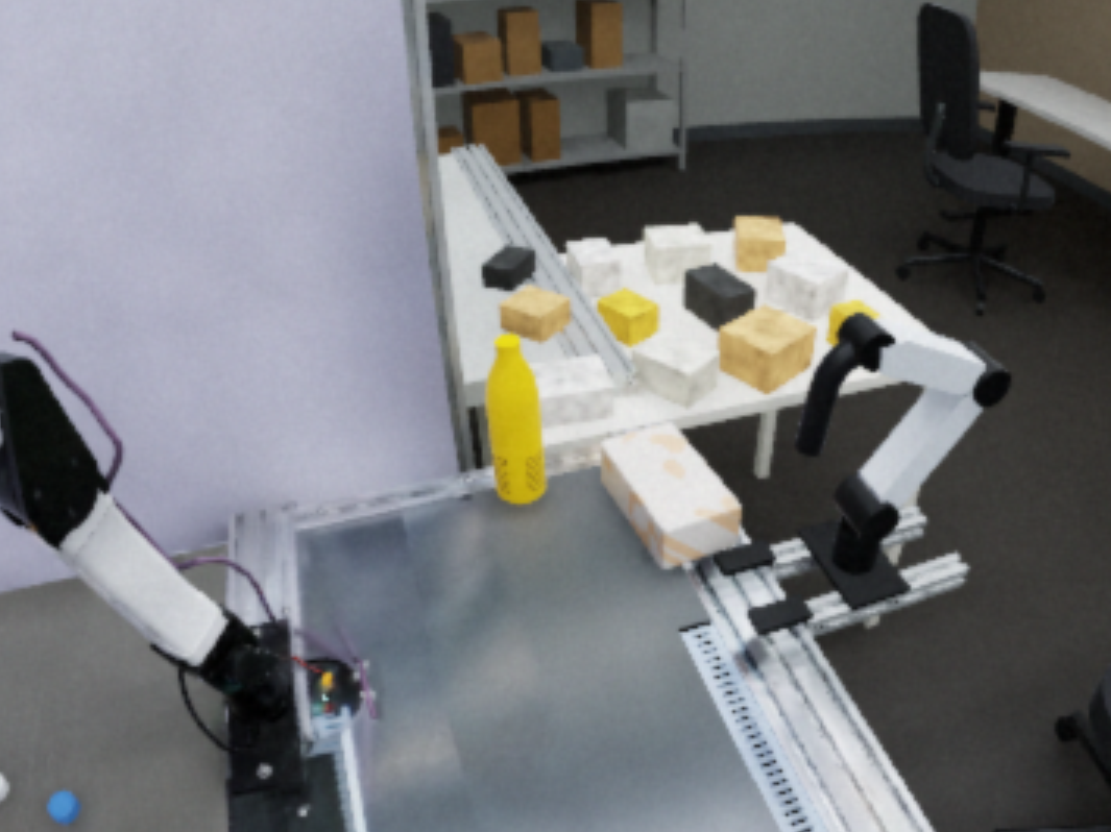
Between the yellow bottle at <508, 423> and the white marbled block at <658, 364>, the one that comes first in depth is the yellow bottle.
The true width of the white marbled block at <658, 364> is 5 inches.
